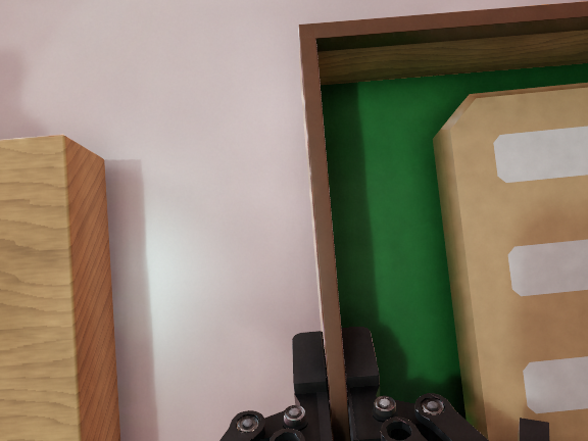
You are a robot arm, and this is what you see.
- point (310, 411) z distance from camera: 14.7 cm
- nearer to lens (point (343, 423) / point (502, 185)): Point (343, 423)
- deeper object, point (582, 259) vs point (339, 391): Point (582, 259)
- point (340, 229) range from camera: 18.9 cm
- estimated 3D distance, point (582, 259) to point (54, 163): 14.2 cm
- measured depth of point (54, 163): 17.7 cm
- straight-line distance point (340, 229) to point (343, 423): 6.0 cm
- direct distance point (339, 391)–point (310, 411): 0.8 cm
